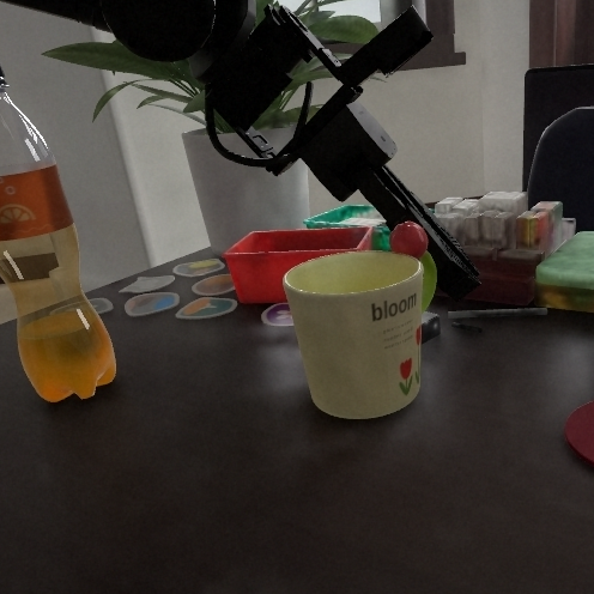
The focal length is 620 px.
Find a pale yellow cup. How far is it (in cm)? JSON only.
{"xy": [352, 339], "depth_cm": 38.9}
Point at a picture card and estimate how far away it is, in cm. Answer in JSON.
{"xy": [206, 308], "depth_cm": 64.9}
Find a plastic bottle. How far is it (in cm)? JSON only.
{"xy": [62, 363], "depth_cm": 46.0}
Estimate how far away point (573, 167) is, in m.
1.039
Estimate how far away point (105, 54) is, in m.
0.681
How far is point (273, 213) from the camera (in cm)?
78.8
